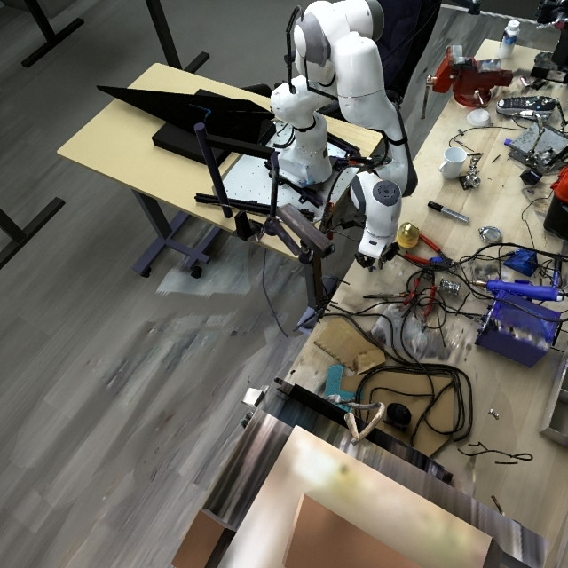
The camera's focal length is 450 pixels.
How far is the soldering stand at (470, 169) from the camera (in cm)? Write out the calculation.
True size ≈ 10.9 cm
Opposite edges: (469, 189), (471, 158)
Size in the image = √((471 − 469)² + (189 − 158)²) = 31 px
Distance from the camera = focal length × true size ÷ size in the image = 450 × 10.9 ÷ 31 = 158.2 cm
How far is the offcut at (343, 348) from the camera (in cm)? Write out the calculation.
True size ≈ 10.4 cm
Opposite edges: (335, 358), (357, 332)
Size in the image = √((357 − 335)² + (358 − 332)²) = 34 px
Distance from the camera = focal length × true size ÷ size in the image = 450 × 10.4 ÷ 34 = 137.6 cm
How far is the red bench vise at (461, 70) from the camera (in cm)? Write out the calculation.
True size ≈ 22.6 cm
Opposite edges: (457, 45), (468, 107)
Size in the image = √((468 − 457)² + (107 − 45)²) = 63 px
Distance from the camera = focal length × true size ÷ size in the image = 450 × 22.6 ÷ 63 = 161.4 cm
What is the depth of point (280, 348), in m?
2.265
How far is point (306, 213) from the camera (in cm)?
160.6
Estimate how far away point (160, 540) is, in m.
1.886
